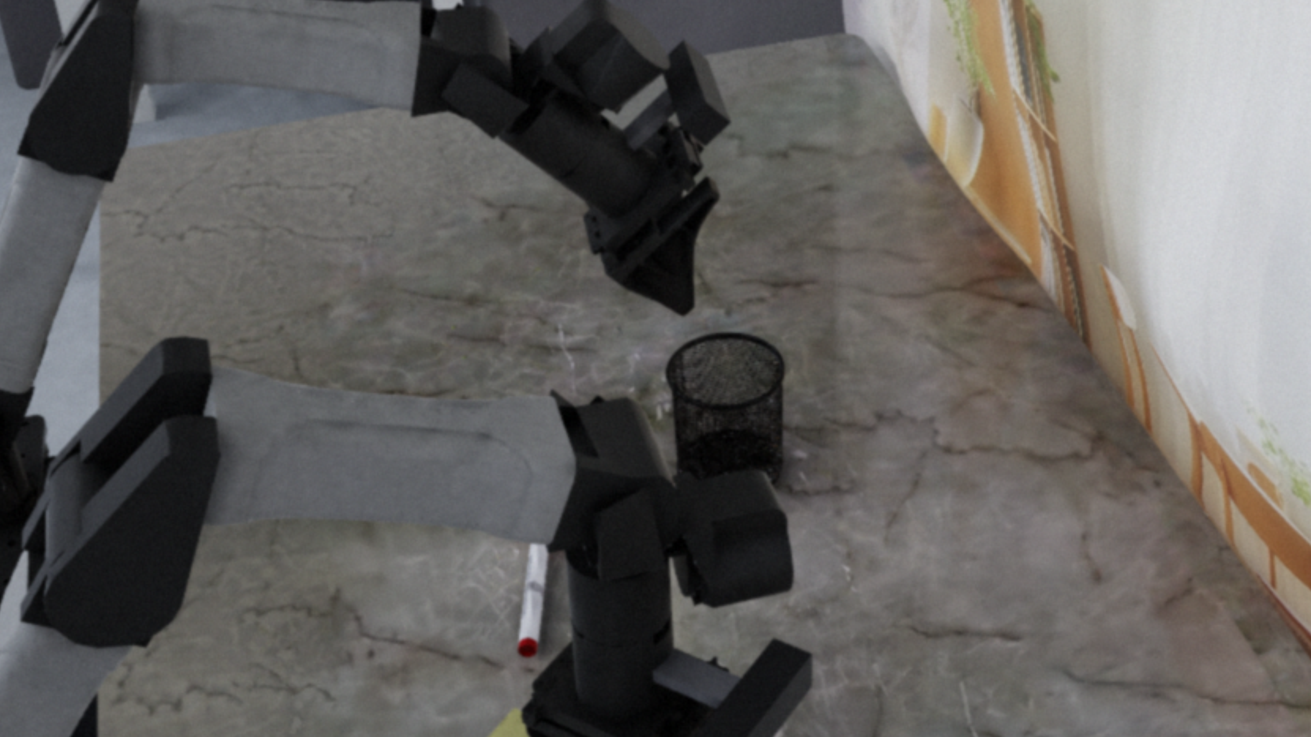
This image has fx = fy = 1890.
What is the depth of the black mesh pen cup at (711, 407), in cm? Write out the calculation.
Actual size: about 8.2 cm
Edge pixels: (673, 406), (782, 410)
Apparent size = sqrt((782 - 673)^2 + (410 - 406)^2) = 109 px
Depth = focal length * actual size / apparent size = 1890 * 8.2 / 109 = 142.2 cm
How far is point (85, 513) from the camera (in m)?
0.885
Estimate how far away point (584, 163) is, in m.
1.310
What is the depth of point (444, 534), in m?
1.412
